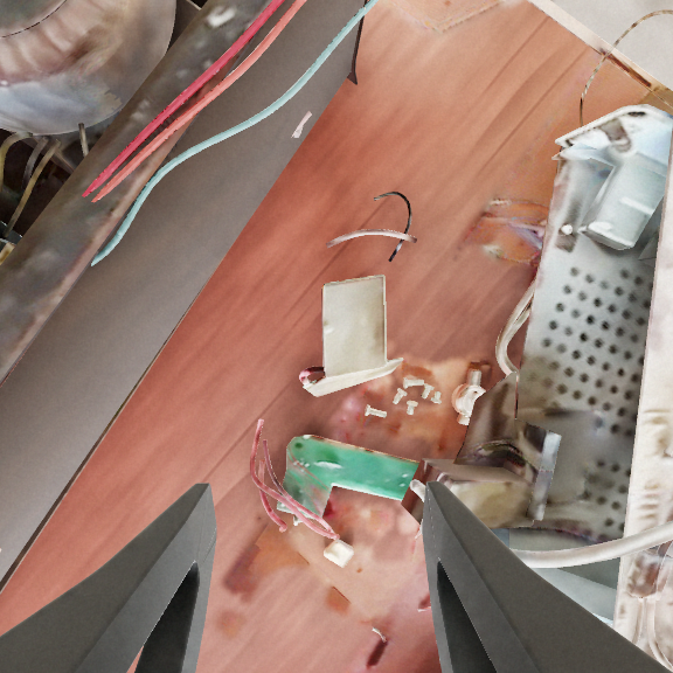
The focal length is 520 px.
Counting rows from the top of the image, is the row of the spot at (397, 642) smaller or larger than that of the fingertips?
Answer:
Larger
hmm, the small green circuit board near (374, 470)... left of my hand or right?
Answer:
Right
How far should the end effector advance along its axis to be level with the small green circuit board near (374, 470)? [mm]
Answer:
Approx. 120 mm
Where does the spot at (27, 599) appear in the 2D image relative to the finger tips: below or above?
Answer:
Below
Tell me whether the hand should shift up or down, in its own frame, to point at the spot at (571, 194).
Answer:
Up
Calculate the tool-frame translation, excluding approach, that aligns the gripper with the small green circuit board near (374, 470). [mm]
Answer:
Right 25 mm, down 95 mm
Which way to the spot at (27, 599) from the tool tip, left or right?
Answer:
Left
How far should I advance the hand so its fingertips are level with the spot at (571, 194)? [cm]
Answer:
Approx. 14.1 cm
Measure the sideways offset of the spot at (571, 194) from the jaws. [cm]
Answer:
Right 10.3 cm
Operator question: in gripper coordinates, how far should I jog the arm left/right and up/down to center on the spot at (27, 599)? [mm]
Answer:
Left 153 mm, down 163 mm
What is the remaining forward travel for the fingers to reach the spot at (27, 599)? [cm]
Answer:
Approx. 9.8 cm
